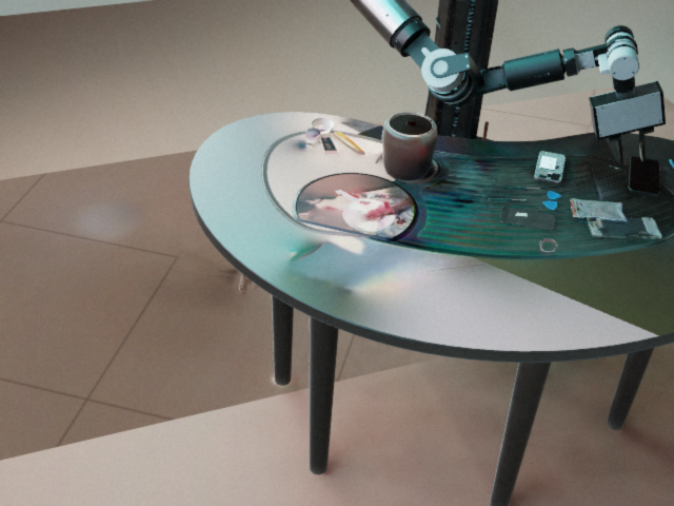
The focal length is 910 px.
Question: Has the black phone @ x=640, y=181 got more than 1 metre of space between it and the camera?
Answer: yes

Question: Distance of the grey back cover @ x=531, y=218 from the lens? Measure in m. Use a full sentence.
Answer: The grey back cover @ x=531, y=218 has a depth from the camera of 1.89 metres.

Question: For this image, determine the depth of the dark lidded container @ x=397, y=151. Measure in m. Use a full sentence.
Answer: The camera depth at the dark lidded container @ x=397, y=151 is 1.92 metres.

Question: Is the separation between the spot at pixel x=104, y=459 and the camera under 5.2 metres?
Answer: yes

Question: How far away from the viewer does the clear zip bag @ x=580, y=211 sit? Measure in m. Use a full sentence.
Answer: The camera depth at the clear zip bag @ x=580, y=211 is 1.91 metres.

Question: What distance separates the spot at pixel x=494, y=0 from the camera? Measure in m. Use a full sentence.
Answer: The spot at pixel x=494, y=0 appears at a camera distance of 2.34 metres.

